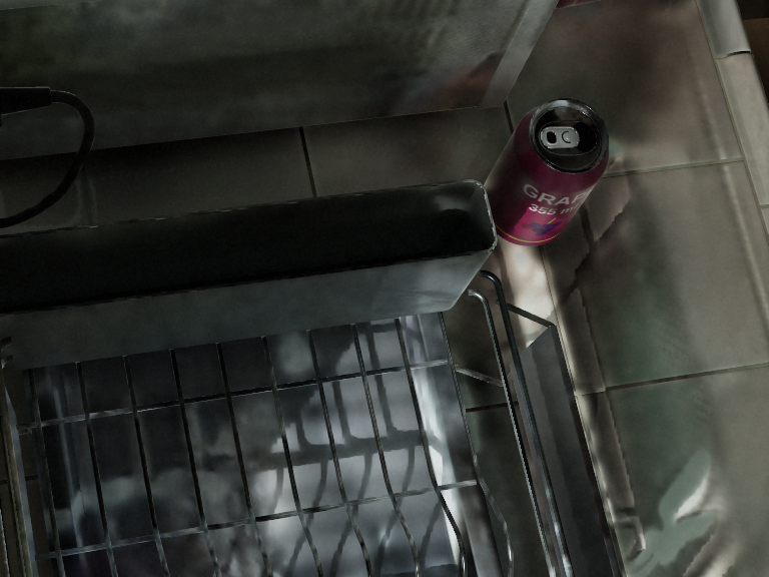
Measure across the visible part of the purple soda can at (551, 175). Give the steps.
Actual size ≈ 6.4 cm
Endpoints: (505, 145), (585, 198)
Size in the image = √((585 - 505)² + (198 - 145)²) = 96 px
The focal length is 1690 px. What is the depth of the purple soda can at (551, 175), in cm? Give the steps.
Distance = focal length × actual size / size in the image = 1690 × 6.4 / 96 = 112.7 cm
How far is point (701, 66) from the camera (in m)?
1.292
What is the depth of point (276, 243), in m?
1.065
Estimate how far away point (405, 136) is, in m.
1.225
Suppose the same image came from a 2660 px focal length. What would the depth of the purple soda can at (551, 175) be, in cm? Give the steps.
Distance = focal length × actual size / size in the image = 2660 × 6.4 / 96 = 177.3 cm
